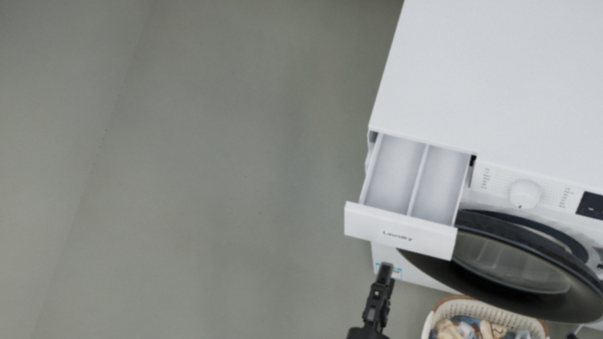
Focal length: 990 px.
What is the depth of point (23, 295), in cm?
255.2
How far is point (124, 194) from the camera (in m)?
2.623
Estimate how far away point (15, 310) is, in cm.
254.2
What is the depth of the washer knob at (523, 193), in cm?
171.6
